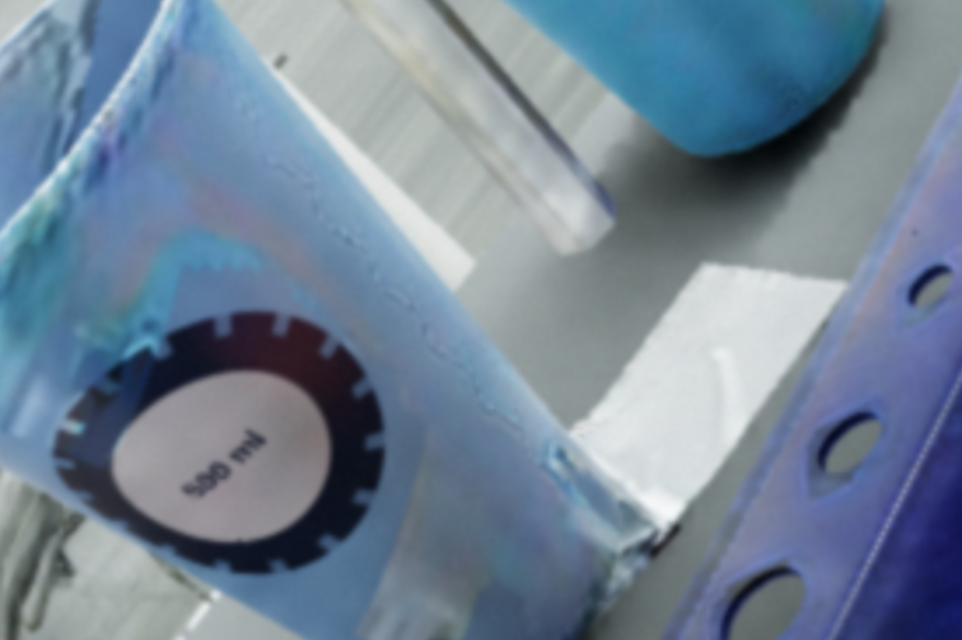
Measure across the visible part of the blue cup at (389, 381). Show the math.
Actual span ~ 15.0 cm
Edge pixels: (7, 40), (623, 590)
Apparent span = sqrt((623 - 7)**2 + (590 - 40)**2) = 826 px
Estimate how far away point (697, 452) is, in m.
0.377
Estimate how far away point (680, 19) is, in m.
0.404
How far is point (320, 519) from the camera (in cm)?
33.1
